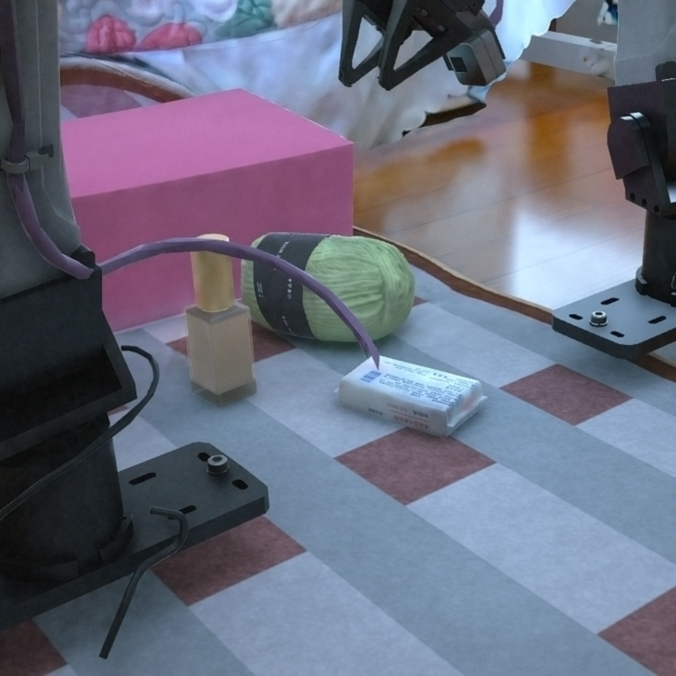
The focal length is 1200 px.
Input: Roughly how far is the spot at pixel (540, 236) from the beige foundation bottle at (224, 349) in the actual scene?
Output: Roughly 389 millimeters.
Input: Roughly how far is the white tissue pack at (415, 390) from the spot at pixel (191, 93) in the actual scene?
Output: Roughly 483 millimeters.
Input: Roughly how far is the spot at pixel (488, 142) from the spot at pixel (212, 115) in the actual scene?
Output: Roughly 407 millimeters.
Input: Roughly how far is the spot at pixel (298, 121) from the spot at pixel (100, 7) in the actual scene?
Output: Roughly 220 millimeters.
